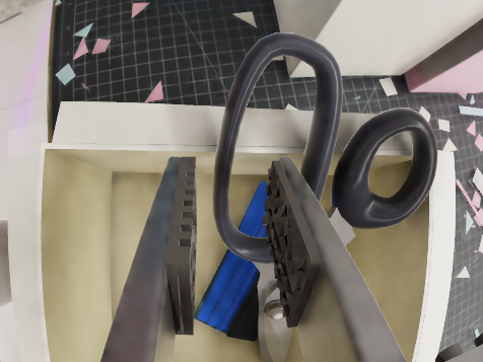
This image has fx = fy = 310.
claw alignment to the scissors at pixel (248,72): 5 mm right, 32 mm up
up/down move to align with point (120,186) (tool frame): 57 mm down
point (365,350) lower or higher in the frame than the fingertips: lower
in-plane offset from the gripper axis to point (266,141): 15 mm right, 5 mm up
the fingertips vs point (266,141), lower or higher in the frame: lower
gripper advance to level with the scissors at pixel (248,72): 12 mm
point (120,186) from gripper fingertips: 125 mm
